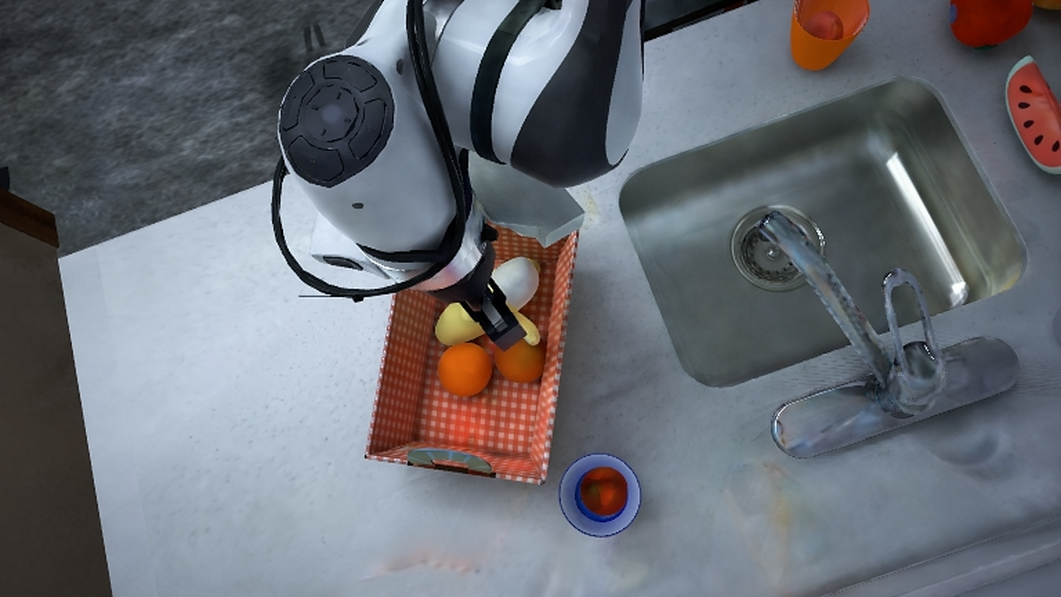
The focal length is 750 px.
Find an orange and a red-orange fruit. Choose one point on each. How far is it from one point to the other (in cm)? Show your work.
Orange: pixel (467, 359), depth ≈ 78.3 cm
Red-orange fruit: pixel (598, 482), depth ≈ 72.0 cm
Gap across the image ≈ 17.3 cm
Depth gap = 78.3 − 72.0 = 6.3 cm
Total distance = √(gap across the image² + depth gap²) = √(17.3² + 6.3²) = 18.4 cm
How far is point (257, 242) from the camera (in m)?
0.891
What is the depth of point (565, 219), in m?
0.546
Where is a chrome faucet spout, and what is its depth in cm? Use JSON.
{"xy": [784, 230], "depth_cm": 66.8}
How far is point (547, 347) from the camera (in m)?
0.798
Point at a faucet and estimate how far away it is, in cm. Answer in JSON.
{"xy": [822, 431], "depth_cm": 75.0}
